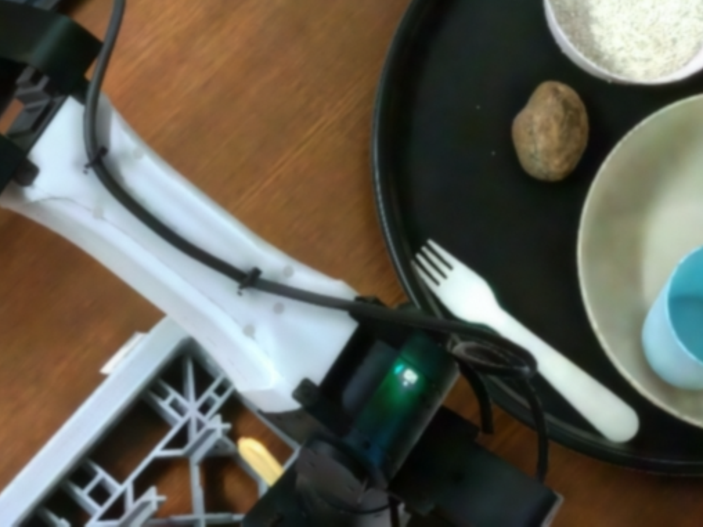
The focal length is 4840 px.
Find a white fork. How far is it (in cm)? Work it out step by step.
Pixel: (569, 382)
Opposite edges: (446, 278), (631, 438)
Apparent span = √((631 − 446)² + (438 − 278)²) = 245 px
Physical span ≈ 13.9 cm
Distance from the camera = focal length × physical span / apparent span = 4840 × 13.9 / 245 = 274.6 cm
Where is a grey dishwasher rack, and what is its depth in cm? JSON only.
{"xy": [72, 447], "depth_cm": 263.0}
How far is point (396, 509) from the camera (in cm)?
238.1
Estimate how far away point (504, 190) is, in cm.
278.2
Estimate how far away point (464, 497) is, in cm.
233.1
